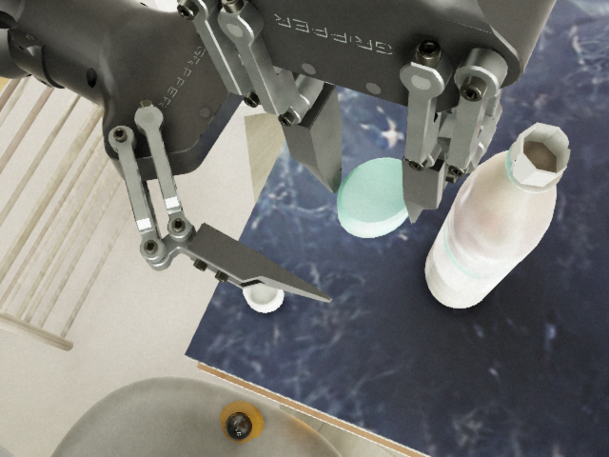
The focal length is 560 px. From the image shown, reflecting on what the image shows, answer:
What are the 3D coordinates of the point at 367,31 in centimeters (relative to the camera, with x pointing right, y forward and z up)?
(1.5, 13.4, 4.7)

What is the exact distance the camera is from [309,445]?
89.9 centimetres

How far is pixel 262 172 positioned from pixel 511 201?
1087mm

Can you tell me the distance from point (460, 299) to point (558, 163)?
0.167 metres

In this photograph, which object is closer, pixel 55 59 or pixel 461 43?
pixel 461 43

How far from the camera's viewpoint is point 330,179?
23.5cm

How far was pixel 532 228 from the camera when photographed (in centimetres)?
31.8

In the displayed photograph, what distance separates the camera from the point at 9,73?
0.253m

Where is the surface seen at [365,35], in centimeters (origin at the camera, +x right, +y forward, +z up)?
(1.5, 13.5, 4.6)

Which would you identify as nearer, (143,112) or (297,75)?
(297,75)

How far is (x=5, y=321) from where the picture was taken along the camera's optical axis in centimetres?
98.5

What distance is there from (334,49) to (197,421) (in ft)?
2.828

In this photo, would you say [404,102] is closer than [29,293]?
Yes

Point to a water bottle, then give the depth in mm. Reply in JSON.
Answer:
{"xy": [500, 225], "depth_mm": 319}

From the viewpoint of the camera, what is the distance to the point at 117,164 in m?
0.229

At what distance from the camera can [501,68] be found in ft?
0.391

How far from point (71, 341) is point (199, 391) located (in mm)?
456

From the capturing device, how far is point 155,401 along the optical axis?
3.052 feet
